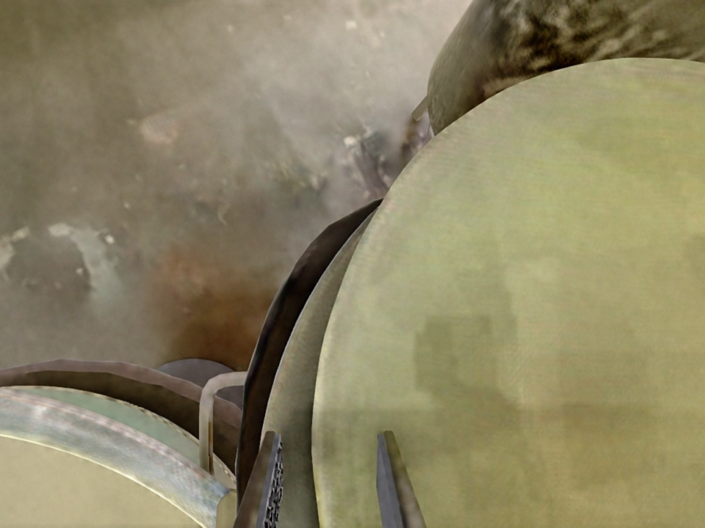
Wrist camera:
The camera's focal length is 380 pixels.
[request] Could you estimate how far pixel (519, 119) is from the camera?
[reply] 199 millimeters
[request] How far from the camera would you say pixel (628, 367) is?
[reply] 182 millimeters
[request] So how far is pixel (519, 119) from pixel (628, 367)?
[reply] 128 millimeters
